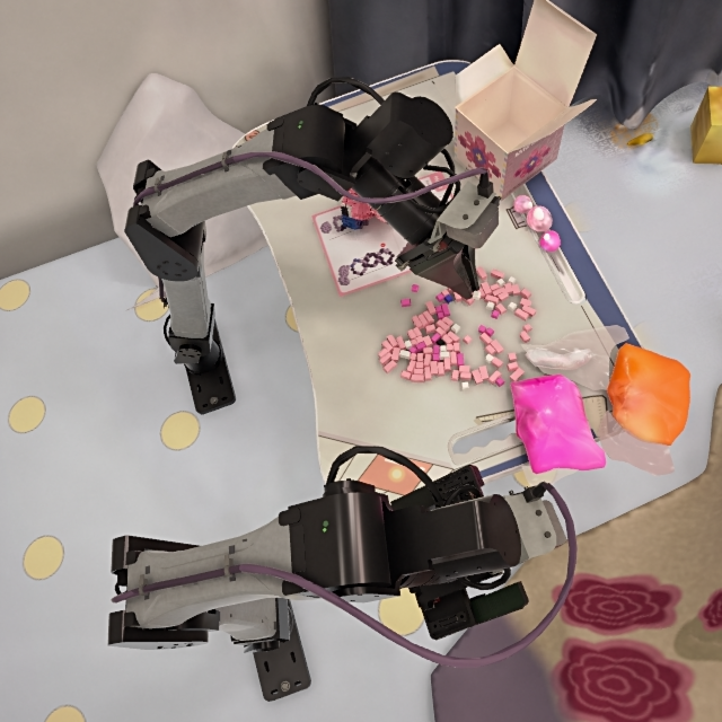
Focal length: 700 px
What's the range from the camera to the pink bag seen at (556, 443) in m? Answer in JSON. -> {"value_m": 0.786}
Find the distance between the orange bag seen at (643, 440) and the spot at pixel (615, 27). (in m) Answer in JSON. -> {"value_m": 0.752}
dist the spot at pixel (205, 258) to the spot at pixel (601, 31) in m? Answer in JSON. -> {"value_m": 0.788}
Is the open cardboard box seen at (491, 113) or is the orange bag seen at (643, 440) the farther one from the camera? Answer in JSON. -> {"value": "open cardboard box"}
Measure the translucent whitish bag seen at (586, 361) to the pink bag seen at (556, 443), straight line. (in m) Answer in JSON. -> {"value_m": 0.113}
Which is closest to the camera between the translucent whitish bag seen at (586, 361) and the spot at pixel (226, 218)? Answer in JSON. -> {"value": "translucent whitish bag seen at (586, 361)"}
